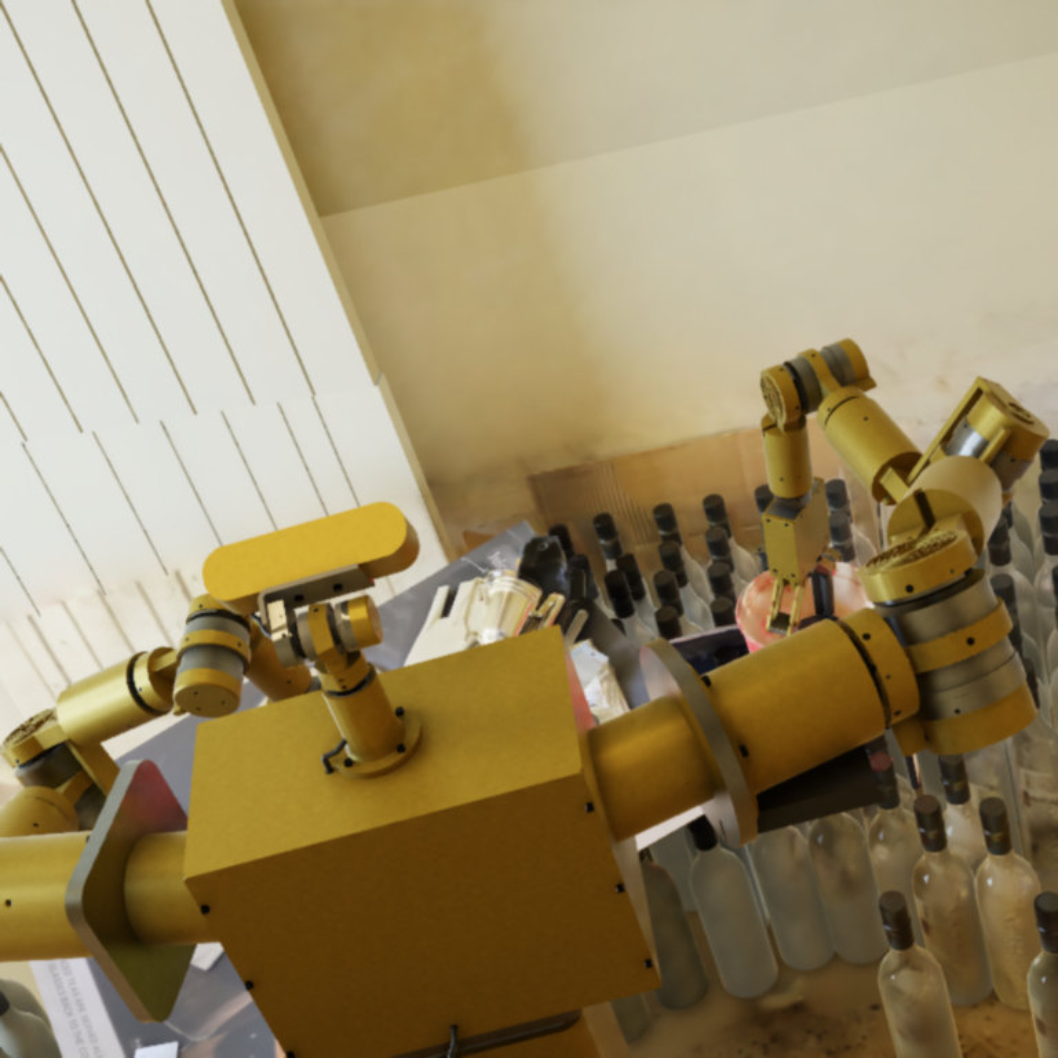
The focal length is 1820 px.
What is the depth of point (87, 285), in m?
2.414
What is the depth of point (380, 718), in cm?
135.2
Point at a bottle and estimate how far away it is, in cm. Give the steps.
Pixel: (794, 898)
Edges: (766, 906), (819, 892)
Size in pixels = sqrt((819 - 766)^2 + (906 - 892)^2) = 55 px
Real size: about 7.1 cm
Depth = focal length * real size / size in pixels = 1820 * 7.1 / 55 = 234.9 cm
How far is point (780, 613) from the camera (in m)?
2.133
